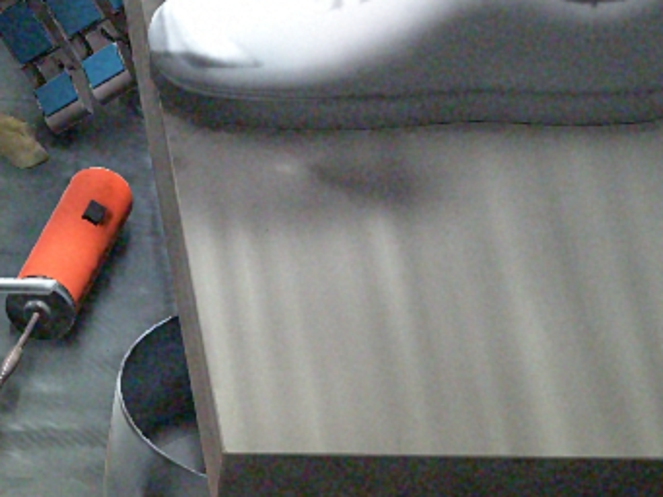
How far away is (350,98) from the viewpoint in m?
2.744

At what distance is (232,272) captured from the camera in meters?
2.646

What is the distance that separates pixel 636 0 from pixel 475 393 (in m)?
0.270

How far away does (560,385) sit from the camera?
260.0cm

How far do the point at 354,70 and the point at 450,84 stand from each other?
2.04 inches

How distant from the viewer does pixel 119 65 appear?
3.033 metres

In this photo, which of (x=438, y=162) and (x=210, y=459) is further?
(x=438, y=162)

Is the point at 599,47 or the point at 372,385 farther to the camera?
the point at 599,47

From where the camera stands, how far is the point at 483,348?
2617mm

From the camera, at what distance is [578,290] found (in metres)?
2.664

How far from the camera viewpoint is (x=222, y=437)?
2.540 m

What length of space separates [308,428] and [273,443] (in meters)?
0.022

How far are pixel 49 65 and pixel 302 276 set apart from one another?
1.481 feet

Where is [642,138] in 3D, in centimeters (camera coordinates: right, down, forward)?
(16.0, -5.6, 277.7)

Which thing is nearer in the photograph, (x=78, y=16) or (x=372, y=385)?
(x=372, y=385)

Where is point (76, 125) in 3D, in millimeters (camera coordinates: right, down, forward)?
(-145, -70, 3083)

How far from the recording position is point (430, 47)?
2741 millimetres
